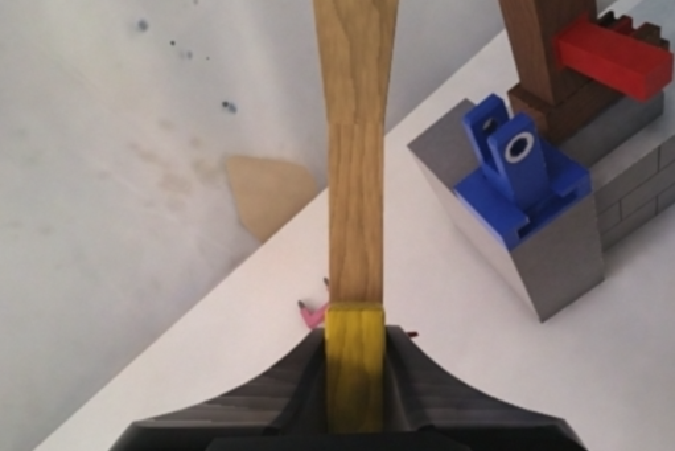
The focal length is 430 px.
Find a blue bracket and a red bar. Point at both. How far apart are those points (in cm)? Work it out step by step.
Blue bracket: pixel (519, 163), depth ≈ 20.6 cm
Red bar: pixel (588, 45), depth ≈ 19.5 cm
Difference across the image ≈ 5.7 cm
Depth difference = 20.6 - 19.5 = 1.1 cm
Total distance = √(difference across the image² + depth difference²) = √(5.7² + 1.1²) = 5.8 cm
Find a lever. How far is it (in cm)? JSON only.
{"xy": [357, 191], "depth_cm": 10.8}
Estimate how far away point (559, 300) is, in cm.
30.1
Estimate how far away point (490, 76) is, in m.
0.47
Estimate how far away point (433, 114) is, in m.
0.48
